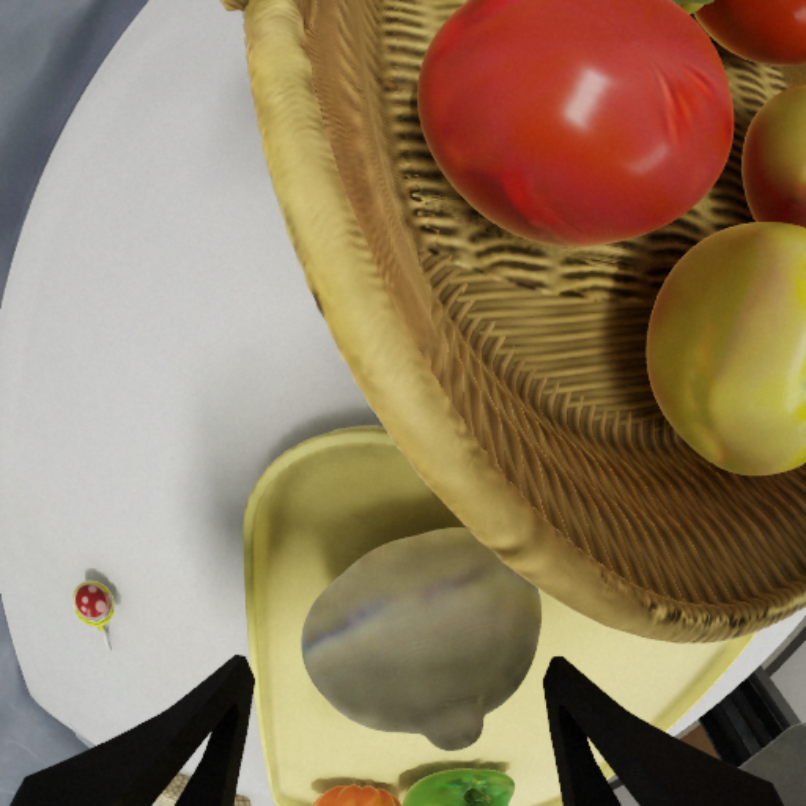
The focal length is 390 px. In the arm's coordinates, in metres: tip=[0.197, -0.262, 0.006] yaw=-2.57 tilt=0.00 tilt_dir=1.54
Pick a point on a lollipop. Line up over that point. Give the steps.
Lollipop: at (99, 600)
Spot straight below the gripper: (399, 580)
Gap right in the picture ≈ -0.156 m
Gap up in the picture ≈ -0.035 m
Picture right, in the arm's axes = (cos(yaw), sin(yaw)) = (cos(-2.57), sin(-2.57)) = (-0.841, -0.541)
Picture up, in the arm's axes = (-sin(yaw), cos(yaw)) = (0.541, -0.841)
Move = gap right × picture right + gap up × picture up = -0.156 × (-0.841, -0.541) + (-0.035) × (0.541, -0.841) = (0.112, 0.114) m
New position = tip + move = (0.197, -0.262) + (0.112, 0.114) = (0.309, -0.148) m
Length of the move = √(0.112² + 0.114²) = 0.160 m
Lined up already (within 0.02 m)? 0.160 ≥ 0.02, so no
